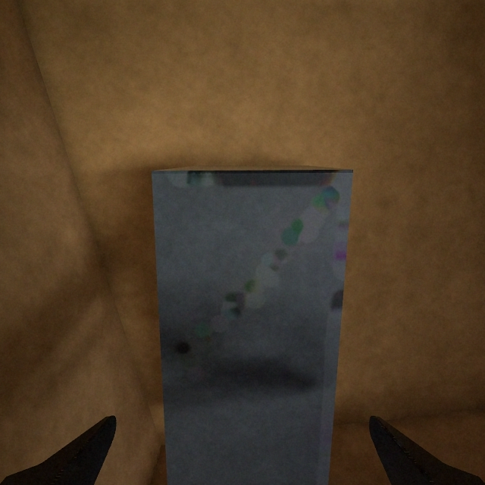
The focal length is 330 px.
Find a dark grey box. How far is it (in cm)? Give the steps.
Pixel: (286, 286)
Opposite edges: (159, 325), (340, 325)
Size in the image = 340 - 159 = 181 px
True size ≈ 7.1 cm
Depth = focal length * true size / size in the image = 330 * 7.1 / 181 = 12.9 cm
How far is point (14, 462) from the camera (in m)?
0.129
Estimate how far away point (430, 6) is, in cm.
19.1
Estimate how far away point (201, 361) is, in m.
0.135
